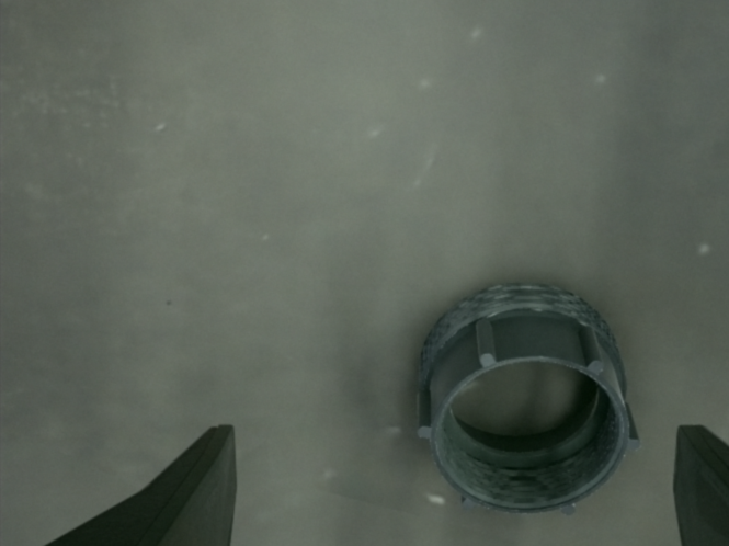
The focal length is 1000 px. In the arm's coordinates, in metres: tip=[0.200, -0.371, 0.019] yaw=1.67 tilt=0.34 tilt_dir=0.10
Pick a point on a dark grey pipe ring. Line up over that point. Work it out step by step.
Dark grey pipe ring: at (508, 310)
Where the gripper would land: (442, 253)
Error right in the picture ≈ 0.017 m
Error up in the picture ≈ -0.011 m
Picture right, in the arm's axes = (cos(yaw), sin(yaw)) = (cos(1.67), sin(1.67)) = (-0.099, 0.995)
Picture up, in the arm's axes = (-sin(yaw), cos(yaw)) = (-0.995, -0.099)
Move = error right · picture right + error up · picture up = 0.017 · (-0.099, 0.995) + (-0.011) · (-0.995, -0.099) = (0.009, 0.018) m
Target = tip + move = (0.200, -0.371) + (0.009, 0.018) = (0.209, -0.353) m
Length of the move = √(0.009² + 0.018²) = 0.02012 m
Lined up before the move (within 0.02 m)? 0.02012 ≥ 0.02, so no
